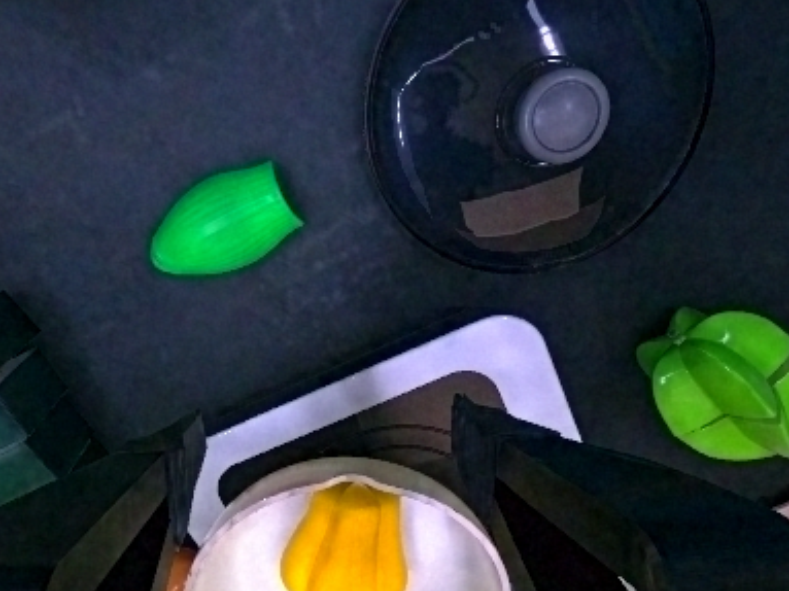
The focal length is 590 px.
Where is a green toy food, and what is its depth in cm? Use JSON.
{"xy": [715, 355], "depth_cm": 20.0}
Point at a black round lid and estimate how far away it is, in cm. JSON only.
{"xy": [493, 81], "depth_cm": 18.7}
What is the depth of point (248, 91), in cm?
20.5
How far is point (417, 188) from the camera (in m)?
0.205
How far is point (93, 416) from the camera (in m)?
0.256
